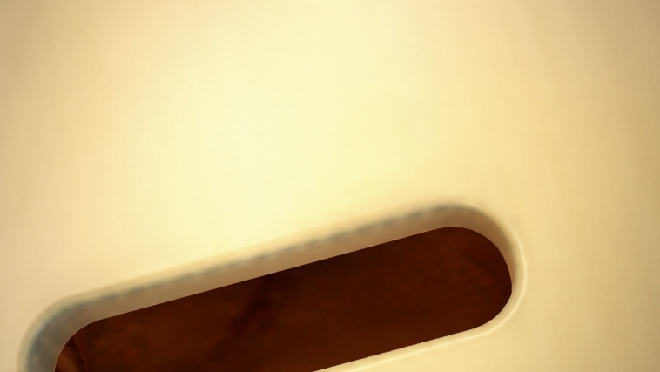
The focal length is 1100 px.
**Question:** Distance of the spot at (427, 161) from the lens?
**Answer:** 13.3 centimetres

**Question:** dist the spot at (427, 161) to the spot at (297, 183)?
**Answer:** 1.6 centimetres

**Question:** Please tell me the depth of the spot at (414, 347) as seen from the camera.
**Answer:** 12.7 centimetres

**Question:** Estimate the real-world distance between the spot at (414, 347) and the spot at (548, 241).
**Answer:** 2.0 centimetres

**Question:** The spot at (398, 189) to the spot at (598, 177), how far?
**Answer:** 2.4 centimetres

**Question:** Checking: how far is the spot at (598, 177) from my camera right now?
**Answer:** 13.0 centimetres

